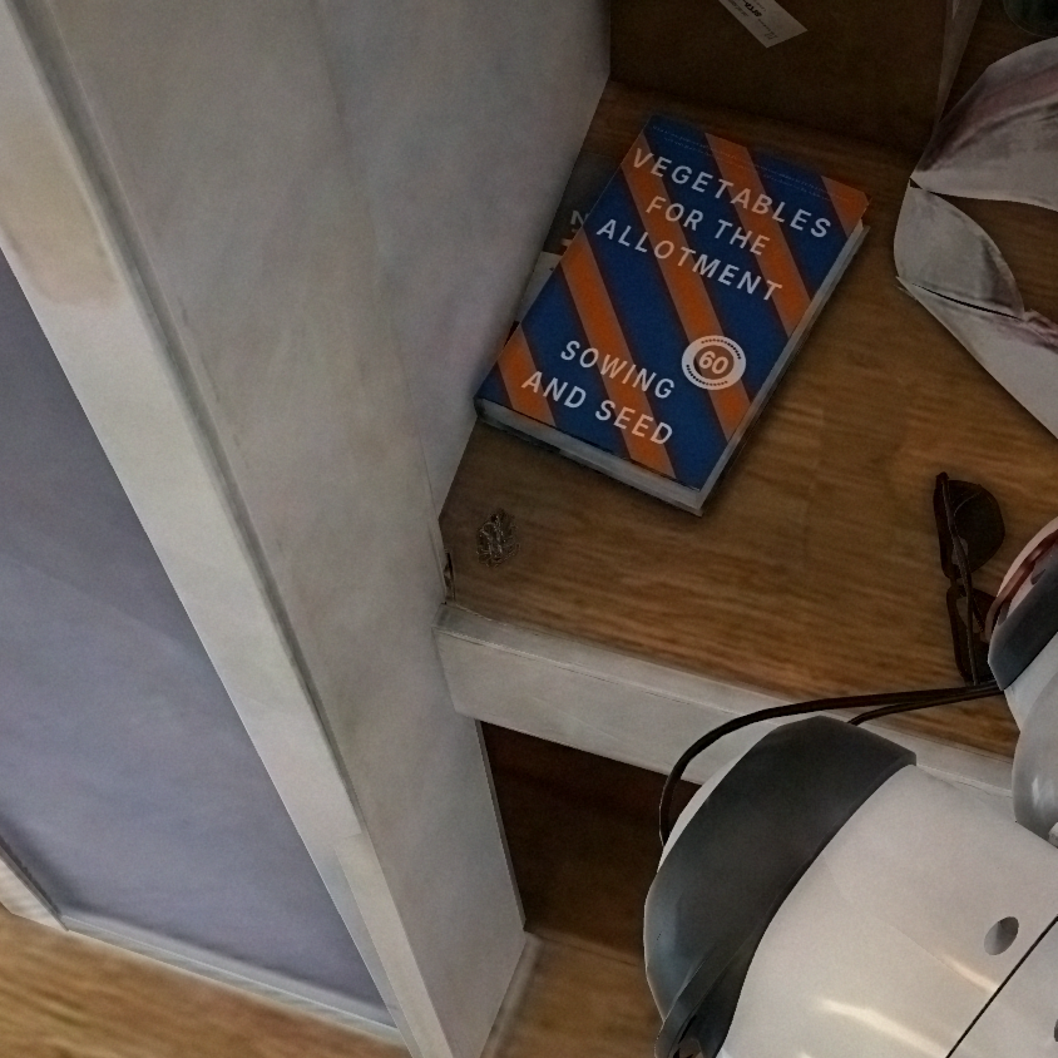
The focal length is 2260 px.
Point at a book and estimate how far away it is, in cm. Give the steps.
Location: (637, 374)
Edge pixels: (582, 466), (764, 154)
Apparent size = √((764 - 582)² + (466 - 154)²) = 361 px
Physical size ≈ 23.9 cm
Distance = focal length × physical size / apparent size = 2260 × 23.9 / 361 = 149.6 cm
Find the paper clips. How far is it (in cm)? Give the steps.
Location: (493, 538)
Edge pixels: (492, 512), (501, 564)
Apparent size = √((501 - 492)² + (564 - 512)²) = 53 px
Physical size ≈ 3.3 cm
Distance = focal length × physical size / apparent size = 2260 × 3.3 / 53 = 140.7 cm
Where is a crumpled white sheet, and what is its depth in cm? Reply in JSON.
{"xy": [998, 147], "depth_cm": 142.5}
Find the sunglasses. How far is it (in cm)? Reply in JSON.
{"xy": [979, 520], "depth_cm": 136.0}
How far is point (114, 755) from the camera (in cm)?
152.1
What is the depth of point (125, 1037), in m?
2.069
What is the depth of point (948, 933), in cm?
63.5
